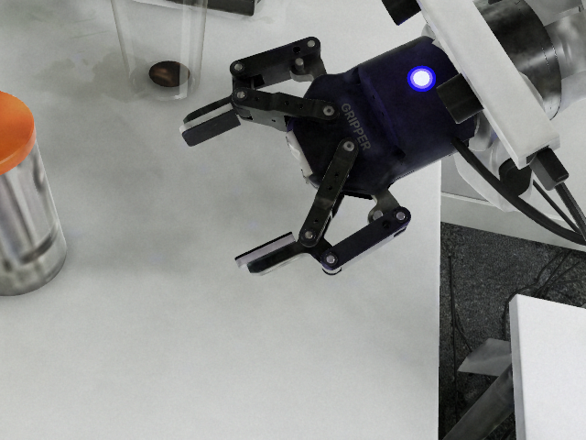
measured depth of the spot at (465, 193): 1.68m.
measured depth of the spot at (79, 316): 0.44m.
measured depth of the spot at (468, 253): 1.69m.
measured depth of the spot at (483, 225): 1.74m.
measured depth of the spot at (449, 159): 1.59m.
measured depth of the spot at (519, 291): 1.62m.
